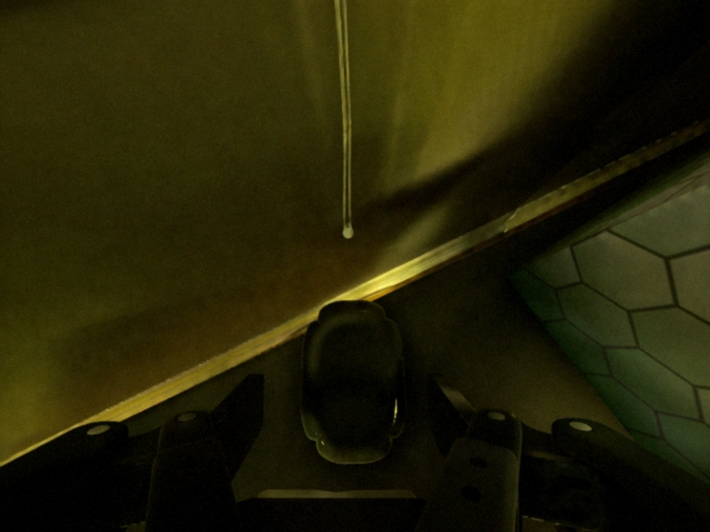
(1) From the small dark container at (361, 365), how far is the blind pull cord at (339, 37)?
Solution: About 13.5cm.
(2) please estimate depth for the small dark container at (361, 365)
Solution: About 12.9cm.
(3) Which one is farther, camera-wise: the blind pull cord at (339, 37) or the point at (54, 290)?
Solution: The point at (54, 290).
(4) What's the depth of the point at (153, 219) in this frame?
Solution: About 19.5cm.
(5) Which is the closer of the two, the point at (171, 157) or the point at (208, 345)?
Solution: The point at (171, 157).
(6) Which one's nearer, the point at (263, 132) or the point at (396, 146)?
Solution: The point at (263, 132).
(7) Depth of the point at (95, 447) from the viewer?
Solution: About 6.9cm.
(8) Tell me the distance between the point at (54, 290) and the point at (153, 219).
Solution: About 9.6cm.
